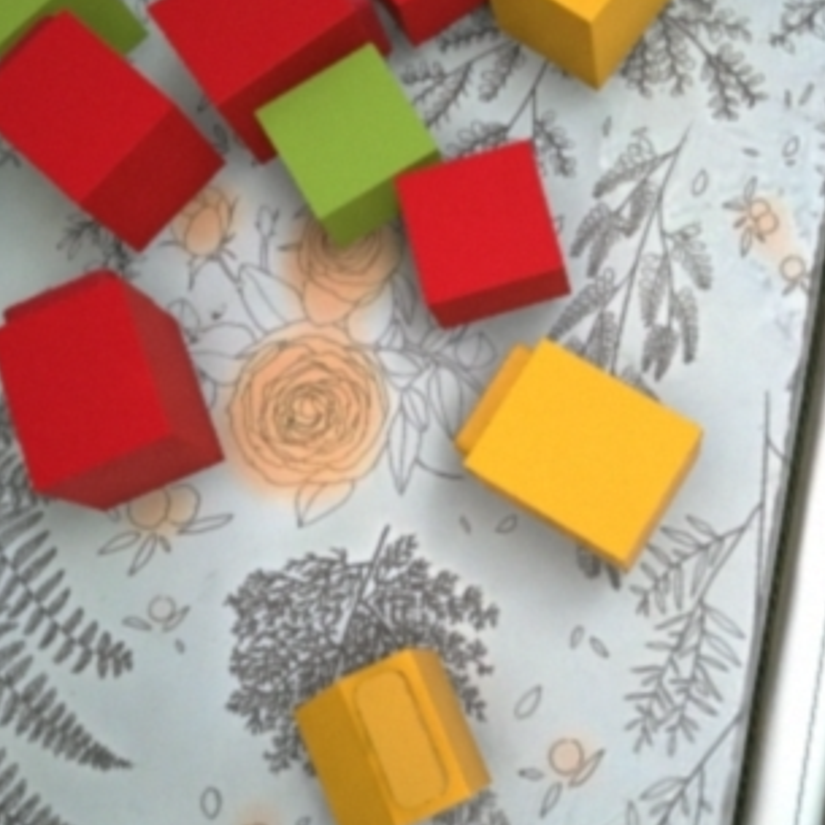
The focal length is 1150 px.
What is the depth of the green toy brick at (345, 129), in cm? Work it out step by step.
True size ~ 3.6 cm
Edge pixels: (313, 76), (397, 215)
Apparent size = sqrt((397 - 313)**2 + (215 - 76)**2) = 162 px
Distance = focal length * true size / apparent size = 1150 * 3.6 / 162 = 25.6 cm
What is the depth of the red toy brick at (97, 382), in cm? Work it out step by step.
True size ~ 5.1 cm
Edge pixels: (63, 284), (137, 497)
Apparent size = sqrt((137 - 63)**2 + (497 - 284)**2) = 225 px
Distance = focal length * true size / apparent size = 1150 * 5.1 / 225 = 26.1 cm
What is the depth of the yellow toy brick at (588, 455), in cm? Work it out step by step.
True size ~ 4.5 cm
Edge pixels: (484, 393), (670, 504)
Apparent size = sqrt((670 - 484)**2 + (504 - 393)**2) = 217 px
Distance = focal length * true size / apparent size = 1150 * 4.5 / 217 = 23.8 cm
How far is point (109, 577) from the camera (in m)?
0.271
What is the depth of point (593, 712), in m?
0.255
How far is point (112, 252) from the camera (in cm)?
28.9
